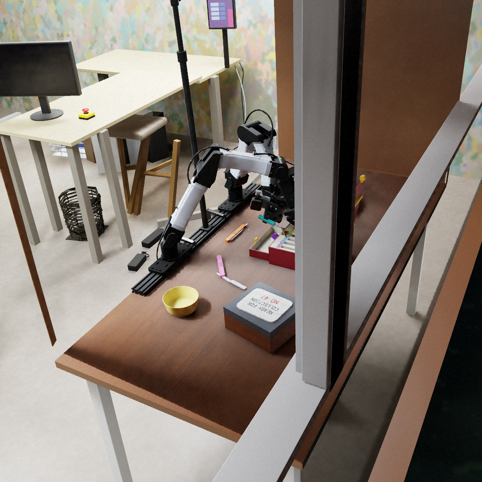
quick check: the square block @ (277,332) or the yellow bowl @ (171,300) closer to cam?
The square block.
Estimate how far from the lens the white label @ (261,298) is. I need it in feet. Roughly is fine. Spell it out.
Six feet.
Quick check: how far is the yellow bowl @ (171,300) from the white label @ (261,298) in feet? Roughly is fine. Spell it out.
One foot.
